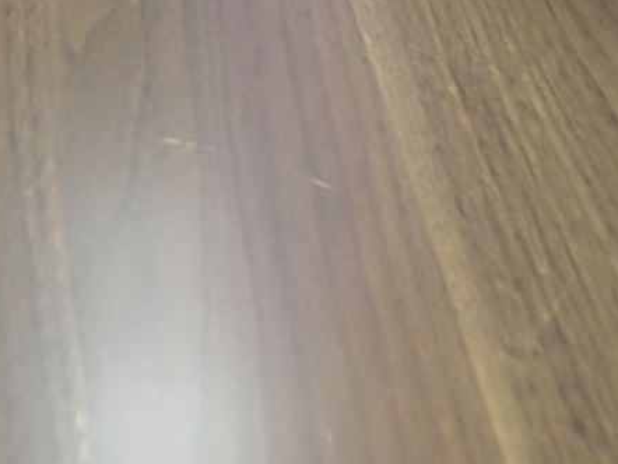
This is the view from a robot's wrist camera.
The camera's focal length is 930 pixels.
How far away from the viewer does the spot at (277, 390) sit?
approx. 18.8 centimetres
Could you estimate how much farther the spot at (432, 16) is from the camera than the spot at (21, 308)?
approx. 5.6 centimetres
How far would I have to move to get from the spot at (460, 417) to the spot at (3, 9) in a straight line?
approx. 16.3 centimetres
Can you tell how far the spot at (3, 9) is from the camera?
approx. 25.1 centimetres
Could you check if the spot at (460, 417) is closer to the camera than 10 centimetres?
no
